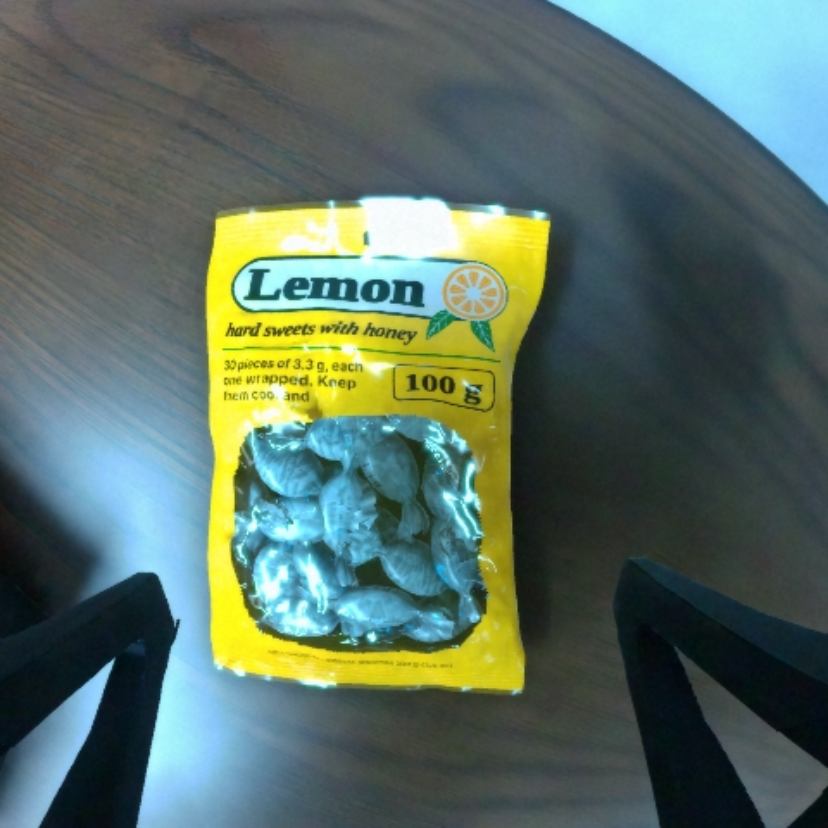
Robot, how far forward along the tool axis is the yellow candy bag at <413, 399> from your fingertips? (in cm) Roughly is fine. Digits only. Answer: 7
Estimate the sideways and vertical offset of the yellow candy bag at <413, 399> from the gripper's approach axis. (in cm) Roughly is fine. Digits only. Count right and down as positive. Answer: 1, -1
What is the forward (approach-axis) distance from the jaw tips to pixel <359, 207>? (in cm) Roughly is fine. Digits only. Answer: 9
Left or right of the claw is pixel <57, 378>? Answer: left
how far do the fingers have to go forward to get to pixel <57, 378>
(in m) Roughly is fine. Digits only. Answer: 0.10
